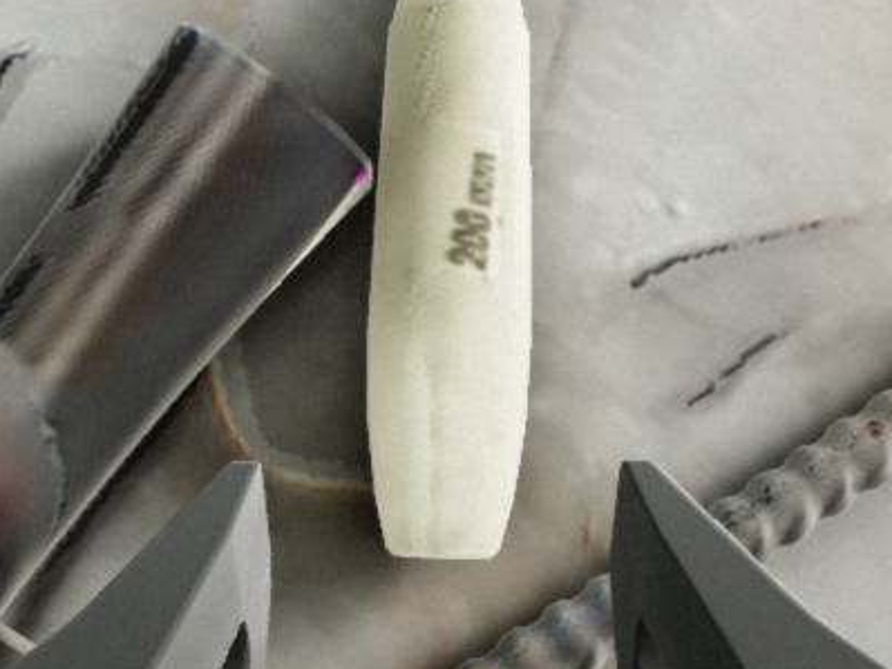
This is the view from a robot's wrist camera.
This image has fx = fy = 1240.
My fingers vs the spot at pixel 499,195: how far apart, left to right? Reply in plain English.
The sideways correction needed to align the end effector with the spot at pixel 499,195 is 0.8 cm to the right.
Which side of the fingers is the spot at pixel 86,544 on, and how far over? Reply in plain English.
To be in line with the spot at pixel 86,544, the fingertips should slide 5.0 cm to the left.
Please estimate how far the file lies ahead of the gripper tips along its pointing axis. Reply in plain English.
The axial distance from the jaws to the file is 6.3 cm.
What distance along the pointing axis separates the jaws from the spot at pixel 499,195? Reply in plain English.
For the fingertips to be even with the spot at pixel 499,195, the arm must advance 6.1 cm.
